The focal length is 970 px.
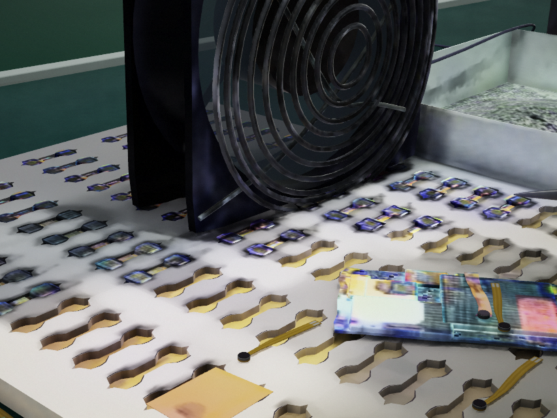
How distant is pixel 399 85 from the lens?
41.5 cm

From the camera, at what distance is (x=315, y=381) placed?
0.27 m

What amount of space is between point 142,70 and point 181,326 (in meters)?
0.11

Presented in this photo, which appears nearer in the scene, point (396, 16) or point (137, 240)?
point (137, 240)

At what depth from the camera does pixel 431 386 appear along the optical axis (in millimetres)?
272

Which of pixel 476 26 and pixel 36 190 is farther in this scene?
pixel 476 26

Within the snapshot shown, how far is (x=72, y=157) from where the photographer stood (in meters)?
0.44

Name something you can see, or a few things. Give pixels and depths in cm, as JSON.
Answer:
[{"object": "rectangular multicoloured slab", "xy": [460, 319], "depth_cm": 30.1}, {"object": "yellow strip", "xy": [516, 375], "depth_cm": 27.7}]

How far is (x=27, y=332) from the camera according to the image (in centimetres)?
29.8

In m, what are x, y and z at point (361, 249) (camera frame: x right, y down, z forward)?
(0.030, 0.015, 0.356)

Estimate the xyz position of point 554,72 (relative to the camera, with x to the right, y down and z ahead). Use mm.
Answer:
(167, -82, 590)

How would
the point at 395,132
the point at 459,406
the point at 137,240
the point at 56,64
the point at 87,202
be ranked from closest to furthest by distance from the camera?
the point at 459,406 → the point at 137,240 → the point at 87,202 → the point at 395,132 → the point at 56,64

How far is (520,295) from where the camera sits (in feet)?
1.04

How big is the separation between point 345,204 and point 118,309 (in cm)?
12.3

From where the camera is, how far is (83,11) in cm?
83.4

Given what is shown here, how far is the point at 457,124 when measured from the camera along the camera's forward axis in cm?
44.2

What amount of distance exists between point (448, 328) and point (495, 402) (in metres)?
0.04

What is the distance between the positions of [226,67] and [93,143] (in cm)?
14.3
